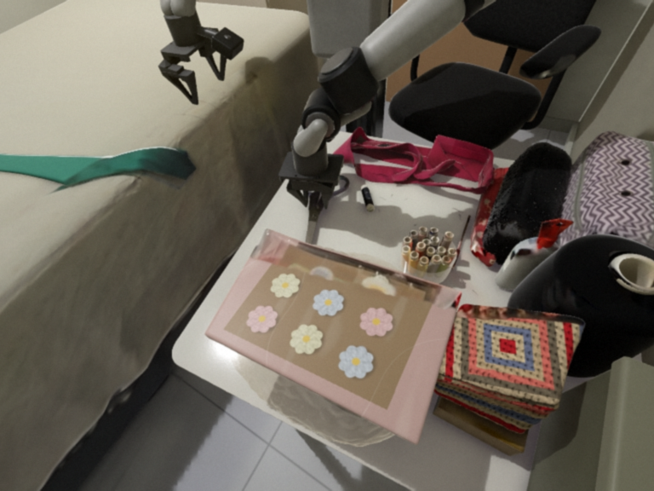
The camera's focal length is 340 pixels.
> Could you estimate how far the pink flowered packet seen at (387, 358) is from the camera?
approx. 35.3 cm
> How far away does the teal fabric strip seen at (77, 164) sit from the point where this was shot?
approx. 74.3 cm
> Calculate the distance from the surface at (494, 63) to the magenta fabric seen at (456, 153).
approx. 132.6 cm
> How far from the camera would you say the office chair seen at (479, 110) is?
approx. 121.6 cm
> Depth ordering question: the surface at (281, 342) in front of the surface at (218, 184) relative to the camera?
yep
> Give me the range from the camera to the magenta fabric seen at (456, 153).
approx. 70.4 cm
> How far does the surface at (557, 396) lie from the point of view of this shot?
approx. 32.1 cm
